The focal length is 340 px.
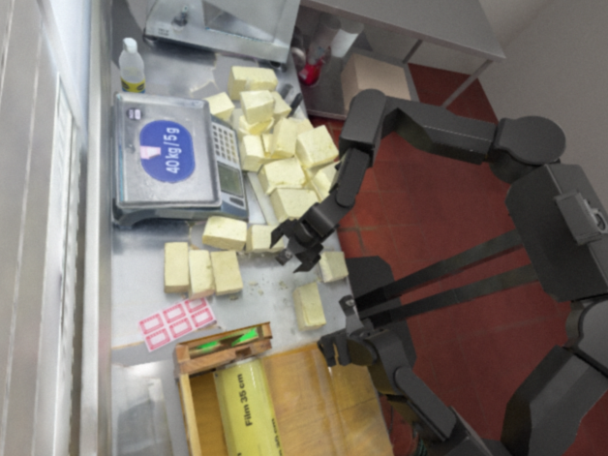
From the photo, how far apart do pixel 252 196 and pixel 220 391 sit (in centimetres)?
57.6

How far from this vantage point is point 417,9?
1.924 meters

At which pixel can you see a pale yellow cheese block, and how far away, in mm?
[204,271], 860 mm

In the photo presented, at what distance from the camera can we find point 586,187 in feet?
2.308

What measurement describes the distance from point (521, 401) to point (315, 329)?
495mm

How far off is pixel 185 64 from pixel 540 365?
129.9 centimetres

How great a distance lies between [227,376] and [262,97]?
75.4 centimetres

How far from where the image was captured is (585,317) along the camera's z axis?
0.620 m

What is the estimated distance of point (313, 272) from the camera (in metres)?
1.037

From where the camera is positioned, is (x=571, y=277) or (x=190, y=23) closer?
(x=571, y=277)

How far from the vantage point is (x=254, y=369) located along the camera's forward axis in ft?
2.221

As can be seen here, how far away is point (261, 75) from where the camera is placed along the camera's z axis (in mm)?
1152

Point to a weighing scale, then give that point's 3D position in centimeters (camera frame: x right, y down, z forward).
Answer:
[158, 137], at (-38.3, -23.7, 89.9)

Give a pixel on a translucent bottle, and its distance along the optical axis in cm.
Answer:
(132, 73), 91.7 cm

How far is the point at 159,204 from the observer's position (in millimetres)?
825

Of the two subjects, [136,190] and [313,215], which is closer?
[313,215]

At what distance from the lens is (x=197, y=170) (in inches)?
35.59

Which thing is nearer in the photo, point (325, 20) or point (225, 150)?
point (225, 150)

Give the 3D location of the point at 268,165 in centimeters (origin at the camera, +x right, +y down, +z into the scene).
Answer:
(-10.7, -18.9, 103.1)

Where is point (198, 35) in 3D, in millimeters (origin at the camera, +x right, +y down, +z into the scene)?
(-357, -655, 1162)
